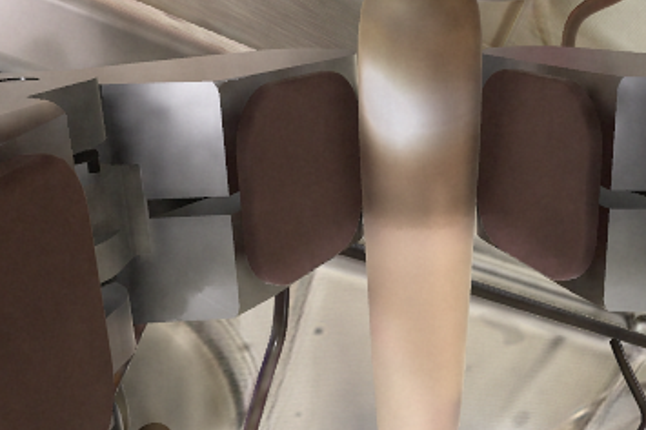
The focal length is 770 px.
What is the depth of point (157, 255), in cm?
10.4
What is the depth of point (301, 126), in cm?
11.3
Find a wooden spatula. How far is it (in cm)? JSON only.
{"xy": [421, 153], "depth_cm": 11.8}
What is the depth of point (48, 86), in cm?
8.4
